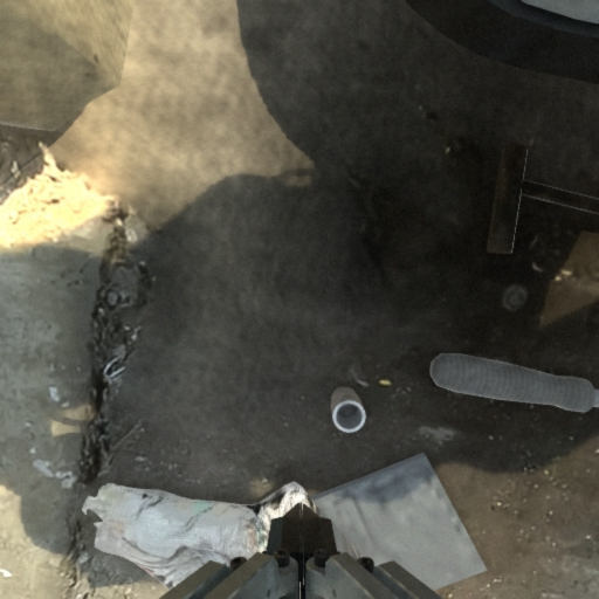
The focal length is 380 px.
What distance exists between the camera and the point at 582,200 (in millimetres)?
307

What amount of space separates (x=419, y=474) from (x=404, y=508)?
0.04 metres

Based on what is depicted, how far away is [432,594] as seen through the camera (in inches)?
3.51

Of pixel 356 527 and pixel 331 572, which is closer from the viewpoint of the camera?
pixel 331 572

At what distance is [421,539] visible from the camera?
34.5cm

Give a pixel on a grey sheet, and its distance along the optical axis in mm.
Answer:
(427, 525), 344 mm

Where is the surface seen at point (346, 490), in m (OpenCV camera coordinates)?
(0.043, 0.175, 0.342)

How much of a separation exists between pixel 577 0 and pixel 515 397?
26.6 cm

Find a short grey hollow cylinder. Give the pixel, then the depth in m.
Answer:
[351, 418], 0.324 m

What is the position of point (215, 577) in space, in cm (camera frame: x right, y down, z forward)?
(-2.2, 7.2, 9.8)

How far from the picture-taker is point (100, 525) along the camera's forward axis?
333 millimetres

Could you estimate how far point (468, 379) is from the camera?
0.30 m

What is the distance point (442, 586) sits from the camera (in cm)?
34.8

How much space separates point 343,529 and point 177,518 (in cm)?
15.1

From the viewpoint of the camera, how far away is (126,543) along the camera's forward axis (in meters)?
0.33

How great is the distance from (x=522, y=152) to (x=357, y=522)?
13.74 inches

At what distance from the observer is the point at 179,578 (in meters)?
0.33

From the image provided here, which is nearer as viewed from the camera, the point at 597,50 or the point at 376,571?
the point at 376,571

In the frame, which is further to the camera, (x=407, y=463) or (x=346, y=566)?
(x=407, y=463)

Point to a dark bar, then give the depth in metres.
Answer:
(508, 185), 0.304 metres
